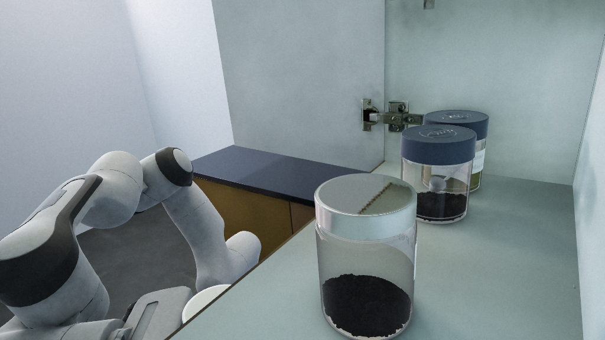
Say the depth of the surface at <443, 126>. ~445mm.
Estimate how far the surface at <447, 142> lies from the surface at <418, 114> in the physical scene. ~209mm.
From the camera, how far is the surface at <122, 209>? ~626mm.
